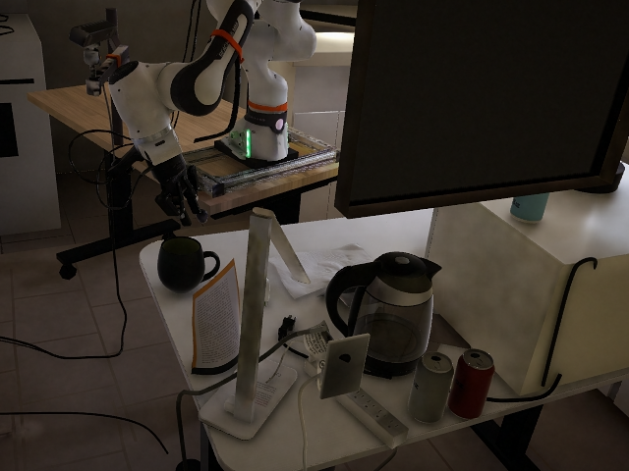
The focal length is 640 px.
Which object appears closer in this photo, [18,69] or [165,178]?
[165,178]

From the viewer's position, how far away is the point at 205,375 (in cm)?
121.3

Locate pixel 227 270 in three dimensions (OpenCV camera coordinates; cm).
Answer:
(-16.6, 6.7, 121.5)

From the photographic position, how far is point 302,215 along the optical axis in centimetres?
318.2

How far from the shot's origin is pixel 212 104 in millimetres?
1230

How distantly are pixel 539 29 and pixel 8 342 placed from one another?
220.3 centimetres

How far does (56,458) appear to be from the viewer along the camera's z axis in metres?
1.916

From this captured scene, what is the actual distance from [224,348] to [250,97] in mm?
870

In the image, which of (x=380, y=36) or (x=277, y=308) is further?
(x=277, y=308)

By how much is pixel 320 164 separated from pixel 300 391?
3.687 ft

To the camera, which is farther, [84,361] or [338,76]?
[338,76]

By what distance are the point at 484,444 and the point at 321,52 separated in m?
1.719

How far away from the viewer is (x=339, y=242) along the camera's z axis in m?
1.718

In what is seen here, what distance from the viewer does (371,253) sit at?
1.684 m

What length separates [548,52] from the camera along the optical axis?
2.698 ft

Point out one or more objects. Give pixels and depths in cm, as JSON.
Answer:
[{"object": "glass electric kettle", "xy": [394, 292], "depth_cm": 118.0}, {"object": "power strip", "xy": [376, 423], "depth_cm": 110.8}, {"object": "black mug", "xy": [185, 267], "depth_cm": 138.3}, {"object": "silver soda can", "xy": [433, 381], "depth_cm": 110.5}, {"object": "red soda can", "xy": [472, 406], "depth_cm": 115.5}, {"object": "white desk lamp", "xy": [251, 398], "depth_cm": 108.2}]

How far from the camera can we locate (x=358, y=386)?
98.5cm

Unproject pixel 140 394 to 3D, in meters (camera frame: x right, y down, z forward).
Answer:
(-0.602, 0.551, 2.184)
